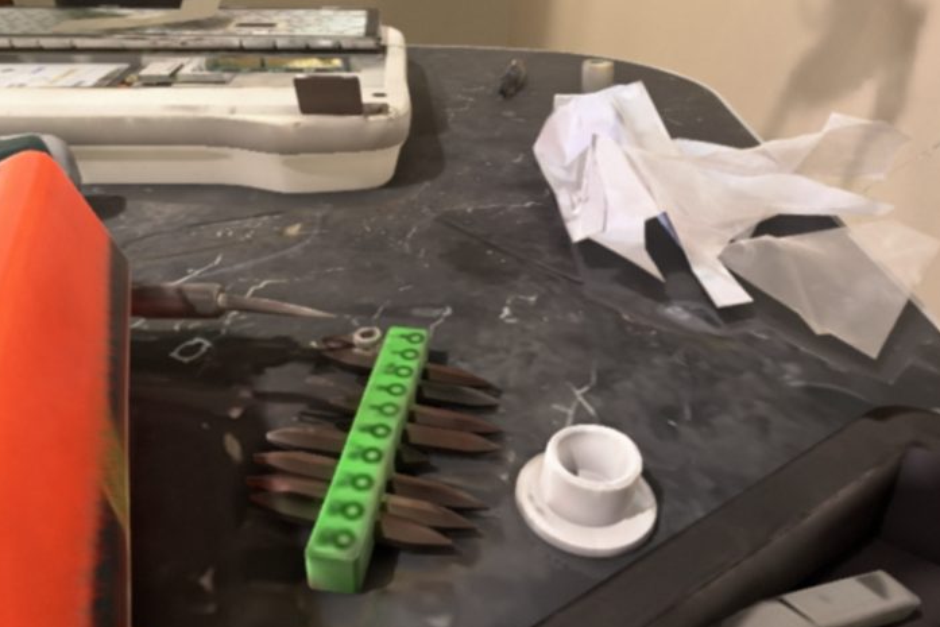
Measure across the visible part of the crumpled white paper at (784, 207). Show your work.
True span ≈ 13.9 cm
Opposite edges: (542, 128), (934, 257)
Span in the image = √((934 - 542)² + (257 - 128)²) = 413 px
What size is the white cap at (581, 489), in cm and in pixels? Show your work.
True span ≈ 2.9 cm
Opposite edges: (561, 430), (605, 556)
Span in the image = √((605 - 561)² + (556 - 430)²) = 133 px
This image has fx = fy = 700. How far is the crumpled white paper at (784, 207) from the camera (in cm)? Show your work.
Depth = focal length × true span / span in the image = 700 × 13.9 / 413 = 23.6 cm
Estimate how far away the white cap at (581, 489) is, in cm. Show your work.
Depth = focal length × true span / span in the image = 700 × 2.9 / 133 = 15.3 cm
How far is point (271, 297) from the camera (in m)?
0.230
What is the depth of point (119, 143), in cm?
28.3
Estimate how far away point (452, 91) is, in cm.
40.7
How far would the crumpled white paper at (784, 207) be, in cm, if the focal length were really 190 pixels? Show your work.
Depth = focal length × true span / span in the image = 190 × 13.9 / 413 = 6.4 cm
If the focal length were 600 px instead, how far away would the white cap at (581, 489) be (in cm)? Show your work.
Depth = focal length × true span / span in the image = 600 × 2.9 / 133 = 13.1 cm
